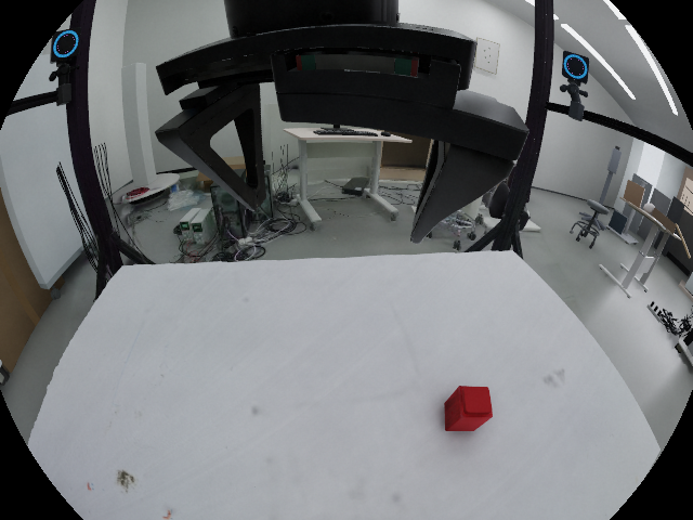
How far would I have to move to get from point (169,249) to the red toy building block at (463,413) in a straight line?
A. 247 cm
B. 176 cm
-> B.
Quick one: depth of the red toy building block at (463,413)?
A. 17 cm
B. 36 cm
-> A.
As seen in the photo, which lies farther from the camera: point (169,249) or point (288,492)?
A. point (169,249)
B. point (288,492)
-> A.
